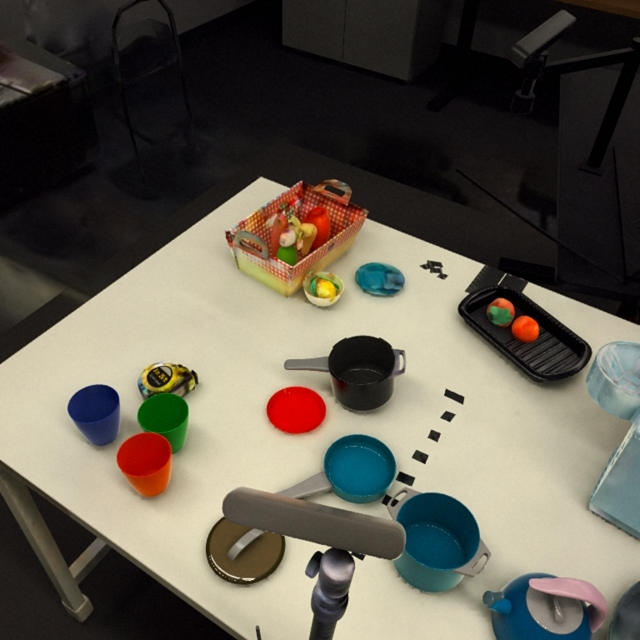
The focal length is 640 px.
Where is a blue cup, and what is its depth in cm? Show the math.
Location: (95, 403)
Opposite edges: (94, 385), (94, 444)
Size in the image = 444 - 385 = 59 px
True size ≈ 9.5 cm
Depth = focal length × true size / size in the image = 640 × 9.5 / 59 = 103.1 cm
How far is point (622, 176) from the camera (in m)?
1.651
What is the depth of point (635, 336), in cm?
126.3
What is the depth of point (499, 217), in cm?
288.9
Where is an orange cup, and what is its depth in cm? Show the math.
Location: (137, 460)
Opposite edges: (144, 432), (144, 495)
Size in the image = 495 - 432 = 63 px
True size ≈ 9.3 cm
Depth = focal length × true size / size in the image = 640 × 9.3 / 63 = 94.5 cm
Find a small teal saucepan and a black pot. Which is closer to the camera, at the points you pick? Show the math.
Small teal saucepan: at (367, 473), depth ≈ 101.0 cm
Black pot: at (359, 362), depth ≈ 115.4 cm
Comparison: 101.0 < 115.4
Closer: small teal saucepan
